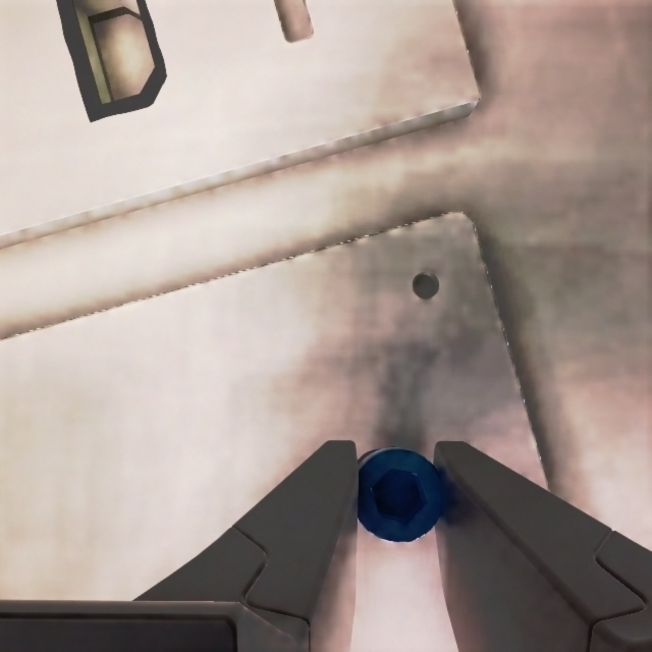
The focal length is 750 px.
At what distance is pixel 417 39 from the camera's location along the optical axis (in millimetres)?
119

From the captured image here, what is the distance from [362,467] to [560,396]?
0.145 feet

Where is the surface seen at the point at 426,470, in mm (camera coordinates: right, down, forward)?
(13, 19, 100)

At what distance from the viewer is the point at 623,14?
5.00 inches

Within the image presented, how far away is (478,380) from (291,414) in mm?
30

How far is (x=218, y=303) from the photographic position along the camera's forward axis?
11.8 cm

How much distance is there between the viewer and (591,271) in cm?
12.6

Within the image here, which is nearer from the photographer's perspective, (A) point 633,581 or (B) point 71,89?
(A) point 633,581

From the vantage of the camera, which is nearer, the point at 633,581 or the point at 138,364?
the point at 633,581

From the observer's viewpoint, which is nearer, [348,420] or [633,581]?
[633,581]

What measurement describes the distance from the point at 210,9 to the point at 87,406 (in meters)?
0.066

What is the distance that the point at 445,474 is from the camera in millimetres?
95

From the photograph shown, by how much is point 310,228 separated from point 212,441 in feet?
0.128

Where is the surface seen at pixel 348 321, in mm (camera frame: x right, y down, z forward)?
(4, -1, 118)

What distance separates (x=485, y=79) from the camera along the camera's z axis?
12.7 centimetres

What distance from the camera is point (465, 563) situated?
0.086 m

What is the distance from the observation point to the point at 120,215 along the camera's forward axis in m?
0.127
